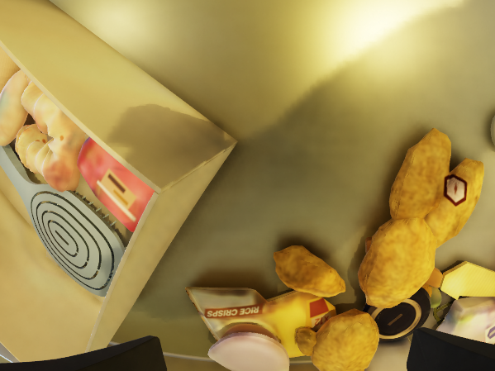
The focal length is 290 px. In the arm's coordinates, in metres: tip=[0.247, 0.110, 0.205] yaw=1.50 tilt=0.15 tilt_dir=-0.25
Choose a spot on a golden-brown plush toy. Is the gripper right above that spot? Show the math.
Golden-brown plush toy: pixel (422, 201)
Spot straight below the gripper: (294, 186)
Gap right in the image ≈ 0.095 m
Gap up in the image ≈ -0.003 m
Image right, in the arm's axes = (cos(yaw), sin(yaw)) = (cos(1.50), sin(1.50)) = (0.071, 0.997)
Image up, in the arm's axes = (-sin(yaw), cos(yaw)) = (-0.997, 0.071)
Move = gap right * image right + gap up * image up = 0.095 * (0.071, 0.997) + (-0.003) * (-0.997, 0.071) = (0.010, 0.095) m
Goal = tip + move = (0.247, 0.110) + (0.010, 0.095) = (0.257, 0.205) m
Length of the move = sqrt(0.010^2 + 0.095^2) = 0.096 m
Lined up (within 0.02 m)? 0.096 >= 0.02, so no
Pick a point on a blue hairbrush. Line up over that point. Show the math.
Blue hairbrush: pixel (83, 238)
Spot straight below the gripper: (294, 186)
Gap right in the image ≈ -0.169 m
Gap up in the image ≈ -0.034 m
Image right, in the arm's axes = (cos(yaw), sin(yaw)) = (cos(1.50), sin(1.50)) = (0.071, 0.997)
Image up, in the arm's axes = (-sin(yaw), cos(yaw)) = (-0.997, 0.071)
Move = gap right * image right + gap up * image up = -0.169 * (0.071, 0.997) + (-0.034) * (-0.997, 0.071) = (0.022, -0.171) m
Goal = tip + move = (0.247, 0.110) + (0.022, -0.171) = (0.269, -0.061) m
Length of the move = sqrt(0.022^2 + (-0.171)^2) = 0.172 m
Lined up before the move (within 0.02 m)? 0.172 >= 0.02, so no
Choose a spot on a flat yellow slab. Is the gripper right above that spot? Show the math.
Flat yellow slab: pixel (482, 280)
Spot straight below the gripper: (294, 186)
Gap right in the image ≈ 0.189 m
Gap up in the image ≈ -0.096 m
Image right, in the arm's axes = (cos(yaw), sin(yaw)) = (cos(1.50), sin(1.50)) = (0.071, 0.997)
Image up, in the arm's axes = (-sin(yaw), cos(yaw)) = (-0.997, 0.071)
Move = gap right * image right + gap up * image up = 0.189 * (0.071, 0.997) + (-0.096) * (-0.997, 0.071) = (0.109, 0.182) m
Goal = tip + move = (0.247, 0.110) + (0.109, 0.182) = (0.356, 0.292) m
Length of the move = sqrt(0.109^2 + 0.182^2) = 0.212 m
Lined up (within 0.02 m)? 0.212 >= 0.02, so no
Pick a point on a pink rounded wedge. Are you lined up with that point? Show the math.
Pink rounded wedge: pixel (243, 355)
Spot straight below the gripper: (294, 186)
Gap right in the image ≈ -0.043 m
Gap up in the image ≈ -0.144 m
Image right, in the arm's axes = (cos(yaw), sin(yaw)) = (cos(1.50), sin(1.50)) = (0.071, 0.997)
Image up, in the arm's axes = (-sin(yaw), cos(yaw)) = (-0.997, 0.071)
Move = gap right * image right + gap up * image up = -0.043 * (0.071, 0.997) + (-0.144) * (-0.997, 0.071) = (0.141, -0.053) m
Goal = tip + move = (0.247, 0.110) + (0.141, -0.053) = (0.388, 0.057) m
Length of the move = sqrt(0.141^2 + (-0.053)^2) = 0.151 m
Lined up (within 0.02 m)? 0.151 >= 0.02, so no
